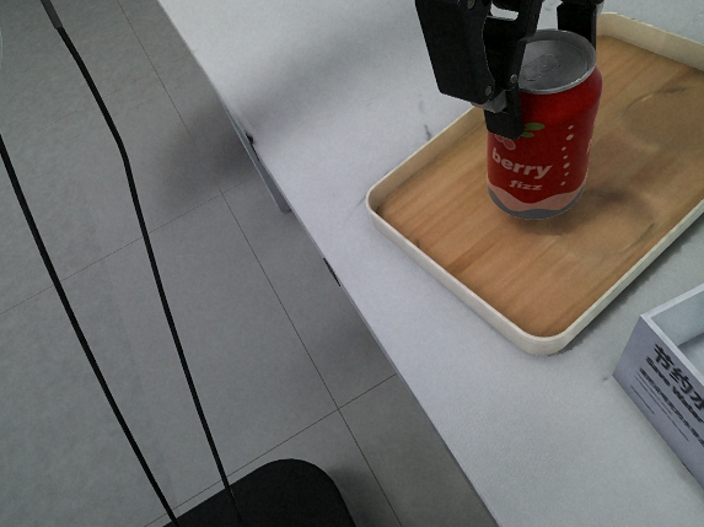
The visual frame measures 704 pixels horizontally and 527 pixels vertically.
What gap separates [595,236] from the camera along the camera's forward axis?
0.397m

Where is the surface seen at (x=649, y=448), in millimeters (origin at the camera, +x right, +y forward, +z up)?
(171, 320, -106)

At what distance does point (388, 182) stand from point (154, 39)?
1563 millimetres

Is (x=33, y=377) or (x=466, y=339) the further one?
(x=33, y=377)

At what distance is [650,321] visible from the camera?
280mm

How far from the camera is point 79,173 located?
143.4 centimetres

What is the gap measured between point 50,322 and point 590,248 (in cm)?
113.1

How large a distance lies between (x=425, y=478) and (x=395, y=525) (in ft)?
0.263

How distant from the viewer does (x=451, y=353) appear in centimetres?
37.8

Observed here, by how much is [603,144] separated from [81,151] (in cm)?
140.9

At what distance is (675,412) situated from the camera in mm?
294

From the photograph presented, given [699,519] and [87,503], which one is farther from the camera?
[87,503]

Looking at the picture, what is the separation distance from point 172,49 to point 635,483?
5.609 ft

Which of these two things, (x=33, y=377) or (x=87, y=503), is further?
(x=33, y=377)

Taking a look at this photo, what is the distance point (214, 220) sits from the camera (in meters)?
1.237

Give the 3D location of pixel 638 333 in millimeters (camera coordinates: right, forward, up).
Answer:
(150, 293, -37)

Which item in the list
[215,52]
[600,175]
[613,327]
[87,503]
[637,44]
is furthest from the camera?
[87,503]

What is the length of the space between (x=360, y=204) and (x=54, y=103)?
1536 millimetres

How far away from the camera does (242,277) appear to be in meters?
1.131

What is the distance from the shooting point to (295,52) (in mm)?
611

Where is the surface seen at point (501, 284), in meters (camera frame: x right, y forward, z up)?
(0.106, 0.392, -0.015)

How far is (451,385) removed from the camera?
36.6 cm

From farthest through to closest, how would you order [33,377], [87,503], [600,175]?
[33,377], [87,503], [600,175]
